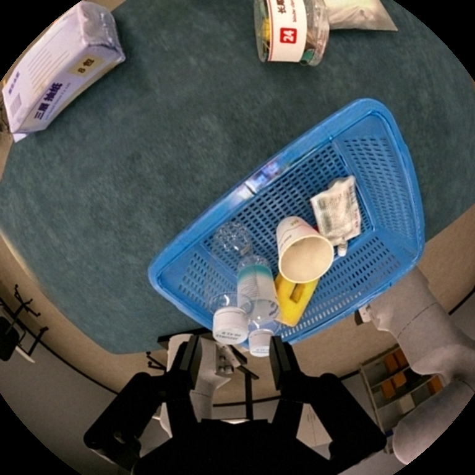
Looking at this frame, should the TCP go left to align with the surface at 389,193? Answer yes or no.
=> no
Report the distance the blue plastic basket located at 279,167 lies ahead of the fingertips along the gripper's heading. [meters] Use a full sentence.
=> The forward offset of the blue plastic basket located at 279,167 from the gripper's fingertips along the gripper's axis is 0.057 meters.
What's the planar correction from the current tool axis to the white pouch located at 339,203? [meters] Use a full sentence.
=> To line the gripper up with the white pouch located at 339,203 in its own frame, it should move 0.143 meters right and 0.102 meters up.
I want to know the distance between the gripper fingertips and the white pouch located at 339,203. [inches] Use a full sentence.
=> Measured at the fingertips, my distance to the white pouch located at 339,203 is 8.9 inches.
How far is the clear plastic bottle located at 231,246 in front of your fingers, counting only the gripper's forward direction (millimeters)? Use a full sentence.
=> Only counting the approach direction, the clear plastic bottle located at 231,246 is forward of the fingertip plane by 105 millimeters.
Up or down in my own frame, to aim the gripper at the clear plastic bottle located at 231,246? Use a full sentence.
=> In gripper coordinates, the vertical direction toward the clear plastic bottle located at 231,246 is up.
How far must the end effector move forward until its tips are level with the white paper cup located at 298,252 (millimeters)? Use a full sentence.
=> For the fingertips to be even with the white paper cup located at 298,252, the arm must advance 171 millimeters.
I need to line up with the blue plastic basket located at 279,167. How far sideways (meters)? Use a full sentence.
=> The side offset from the fingertips to the blue plastic basket located at 279,167 works out to 0.037 meters right.
